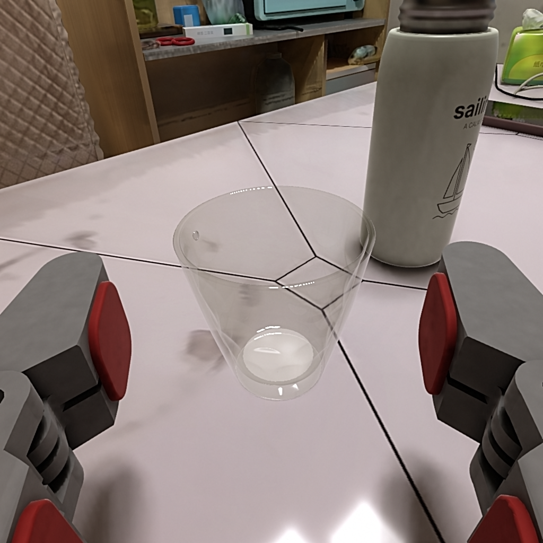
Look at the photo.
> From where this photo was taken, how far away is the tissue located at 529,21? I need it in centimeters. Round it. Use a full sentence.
The camera depth at the tissue located at 529,21 is 69 cm.
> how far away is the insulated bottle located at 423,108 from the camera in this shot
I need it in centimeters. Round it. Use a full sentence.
The distance between the lens and the insulated bottle located at 423,108 is 22 cm.
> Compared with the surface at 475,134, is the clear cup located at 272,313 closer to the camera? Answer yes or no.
yes
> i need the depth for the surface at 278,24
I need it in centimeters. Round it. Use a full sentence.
Relative to the camera, the surface at 278,24 sits at a depth of 126 cm.
